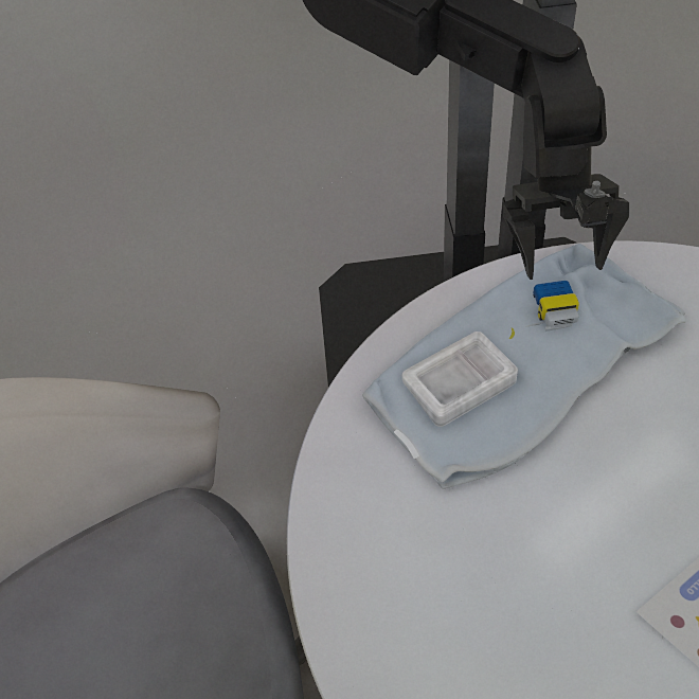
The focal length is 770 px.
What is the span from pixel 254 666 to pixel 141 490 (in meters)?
0.294

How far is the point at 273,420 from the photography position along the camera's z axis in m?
1.733

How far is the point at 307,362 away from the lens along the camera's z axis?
1.834 meters

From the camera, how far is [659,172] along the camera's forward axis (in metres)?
2.176

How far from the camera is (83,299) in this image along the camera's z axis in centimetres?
203.6

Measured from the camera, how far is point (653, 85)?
244.9 cm

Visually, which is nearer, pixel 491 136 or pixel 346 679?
pixel 346 679

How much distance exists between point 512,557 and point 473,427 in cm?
15.2

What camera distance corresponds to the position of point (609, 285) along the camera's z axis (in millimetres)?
957

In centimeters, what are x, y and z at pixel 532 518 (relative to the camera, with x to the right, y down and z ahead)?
(18.8, 17.4, 77.9)

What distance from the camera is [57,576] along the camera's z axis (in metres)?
1.005

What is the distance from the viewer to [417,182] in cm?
223.2

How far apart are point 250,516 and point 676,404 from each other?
97.0 centimetres

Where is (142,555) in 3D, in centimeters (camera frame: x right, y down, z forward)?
(-27.3, 27.2, 101.3)

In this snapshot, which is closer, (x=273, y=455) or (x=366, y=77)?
(x=273, y=455)

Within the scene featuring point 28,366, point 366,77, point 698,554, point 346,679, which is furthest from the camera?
point 366,77

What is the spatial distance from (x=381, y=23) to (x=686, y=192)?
1551 millimetres

